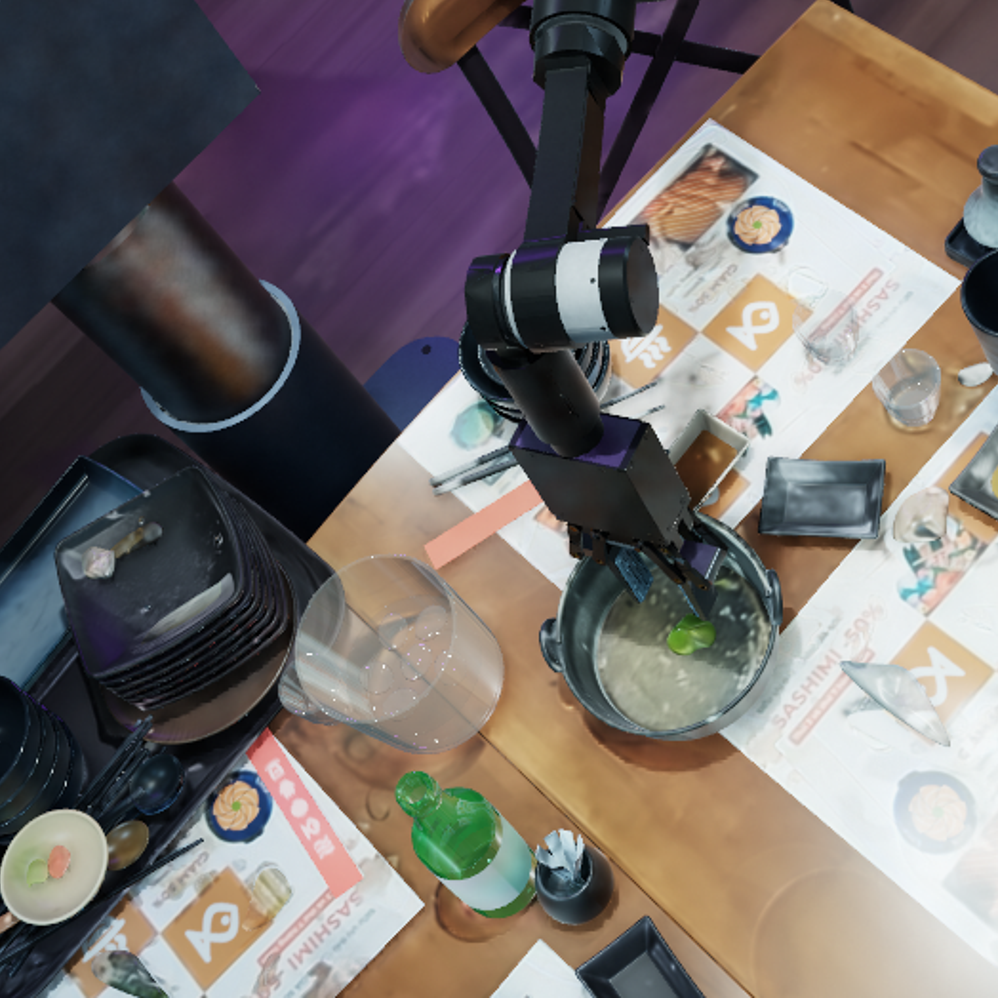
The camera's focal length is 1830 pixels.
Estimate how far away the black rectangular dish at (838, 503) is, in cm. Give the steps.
Real span: about 9.5 cm
Opposite edges: (762, 495), (881, 499)
Span in pixels = sqrt((881 - 762)^2 + (499 - 495)^2) = 119 px
Distance from the camera = focal length * real span / span in pixels = 1830 * 9.5 / 119 = 146.1 cm
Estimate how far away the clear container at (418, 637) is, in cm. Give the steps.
Real span: about 16.8 cm
Opposite edges: (322, 584), (472, 735)
Span in pixels = sqrt((472 - 322)^2 + (735 - 584)^2) = 213 px
Distance from the camera = focal length * real span / span in pixels = 1830 * 16.8 / 213 = 144.3 cm
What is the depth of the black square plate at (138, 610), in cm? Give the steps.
Real span: about 15.7 cm
Opposite edges: (68, 620), (234, 526)
Span in pixels = sqrt((234 - 68)^2 + (620 - 526)^2) = 191 px
Distance from the camera = focal length * real span / span in pixels = 1830 * 15.7 / 191 = 150.4 cm
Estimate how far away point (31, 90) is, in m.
1.23
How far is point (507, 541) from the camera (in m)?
1.54
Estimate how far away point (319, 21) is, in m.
2.99
